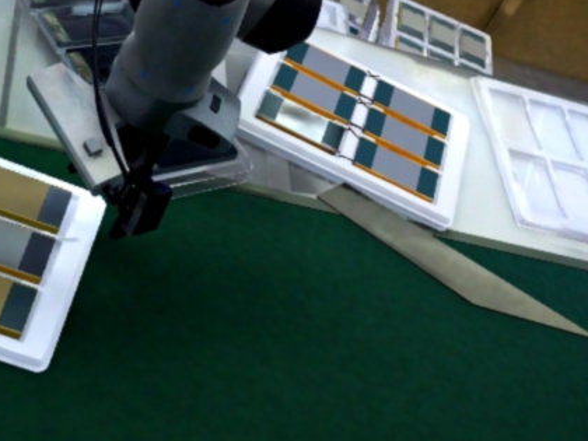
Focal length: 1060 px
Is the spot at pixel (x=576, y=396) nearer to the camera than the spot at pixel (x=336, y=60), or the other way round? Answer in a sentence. That's the spot at pixel (x=576, y=396).
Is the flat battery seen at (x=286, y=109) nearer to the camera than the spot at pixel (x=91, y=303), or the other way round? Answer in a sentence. That's the spot at pixel (x=91, y=303).
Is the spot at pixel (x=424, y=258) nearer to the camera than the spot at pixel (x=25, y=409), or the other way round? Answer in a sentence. That's the spot at pixel (x=25, y=409).
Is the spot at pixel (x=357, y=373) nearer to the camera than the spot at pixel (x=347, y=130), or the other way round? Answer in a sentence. That's the spot at pixel (x=357, y=373).
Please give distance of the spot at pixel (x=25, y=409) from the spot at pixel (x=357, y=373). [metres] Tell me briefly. About 0.38 m apart.
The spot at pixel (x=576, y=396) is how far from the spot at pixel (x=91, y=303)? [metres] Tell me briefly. Best guess: 0.61 m.
